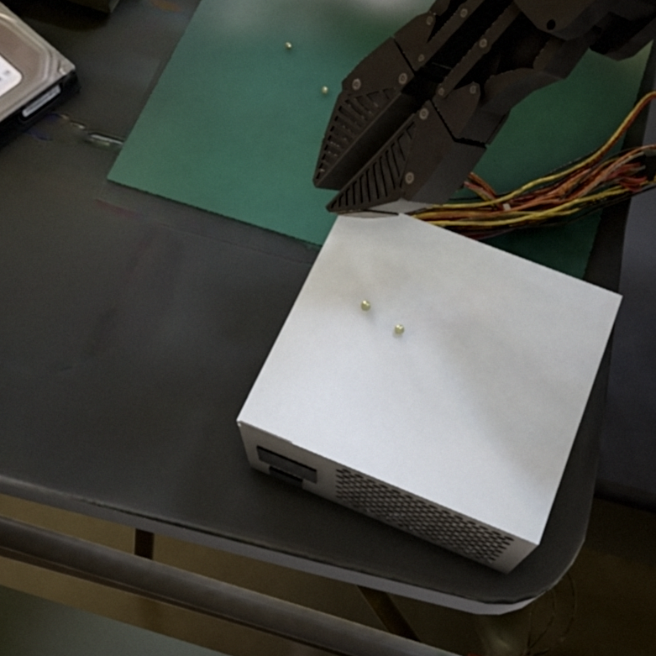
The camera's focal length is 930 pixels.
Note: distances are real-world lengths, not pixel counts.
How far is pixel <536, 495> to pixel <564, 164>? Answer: Around 0.250 m, point to point.
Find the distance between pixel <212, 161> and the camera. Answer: I'd say 0.584 m.
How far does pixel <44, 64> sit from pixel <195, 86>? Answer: I get 0.092 m.
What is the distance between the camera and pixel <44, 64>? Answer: 0.587 m from the camera.
